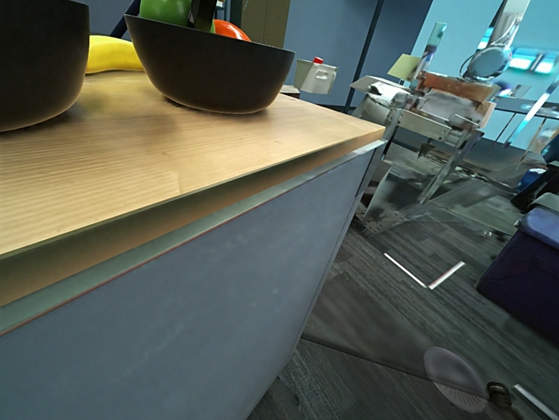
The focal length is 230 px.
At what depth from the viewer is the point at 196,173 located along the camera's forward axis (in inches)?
5.14

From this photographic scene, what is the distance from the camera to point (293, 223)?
0.22 metres

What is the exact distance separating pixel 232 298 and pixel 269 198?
0.300 feet

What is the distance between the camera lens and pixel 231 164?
0.484 ft

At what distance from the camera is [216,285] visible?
0.524 ft

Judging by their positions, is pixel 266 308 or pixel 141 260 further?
pixel 266 308

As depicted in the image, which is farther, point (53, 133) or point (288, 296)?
point (288, 296)

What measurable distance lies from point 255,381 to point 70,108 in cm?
51.0

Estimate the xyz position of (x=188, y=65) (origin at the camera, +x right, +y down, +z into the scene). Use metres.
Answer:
(-0.077, -0.122, 0.197)

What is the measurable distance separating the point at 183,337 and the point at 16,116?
6.18 inches

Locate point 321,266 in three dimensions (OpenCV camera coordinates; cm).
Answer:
(7.6, 10.2, 42.5)

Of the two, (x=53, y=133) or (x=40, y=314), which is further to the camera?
(x=53, y=133)

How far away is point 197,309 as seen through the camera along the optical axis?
155 mm

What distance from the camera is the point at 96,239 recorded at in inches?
3.44

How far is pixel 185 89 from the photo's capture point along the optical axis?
21.5 cm

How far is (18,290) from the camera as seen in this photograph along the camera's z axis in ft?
0.25

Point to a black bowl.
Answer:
[245,79]

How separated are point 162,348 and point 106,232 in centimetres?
9.5
